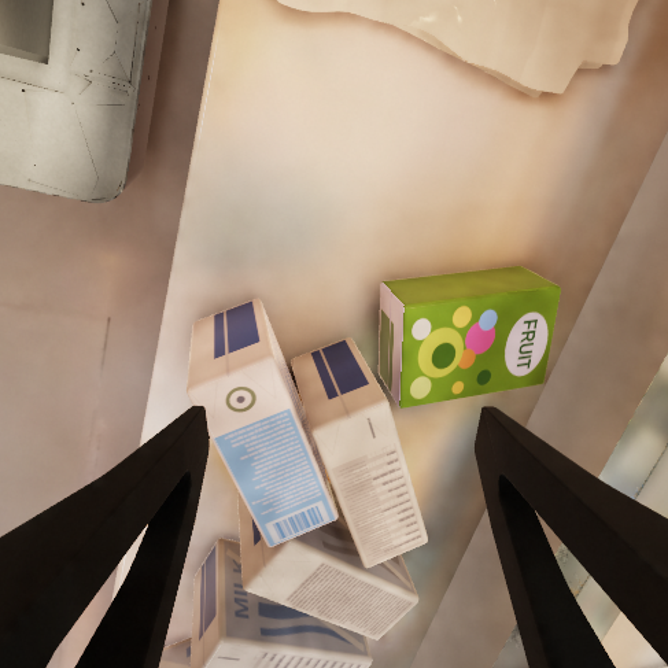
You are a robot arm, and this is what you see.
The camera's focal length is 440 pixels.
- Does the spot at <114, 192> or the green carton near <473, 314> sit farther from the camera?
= spot at <114, 192>
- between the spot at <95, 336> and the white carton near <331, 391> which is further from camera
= spot at <95, 336>
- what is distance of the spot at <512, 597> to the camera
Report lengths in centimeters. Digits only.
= 9.9
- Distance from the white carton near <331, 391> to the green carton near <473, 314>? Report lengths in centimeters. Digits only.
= 8.5
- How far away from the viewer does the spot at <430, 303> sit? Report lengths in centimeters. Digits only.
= 22.7
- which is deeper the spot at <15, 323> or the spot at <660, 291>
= spot at <15, 323>
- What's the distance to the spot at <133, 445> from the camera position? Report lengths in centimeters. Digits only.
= 119.5
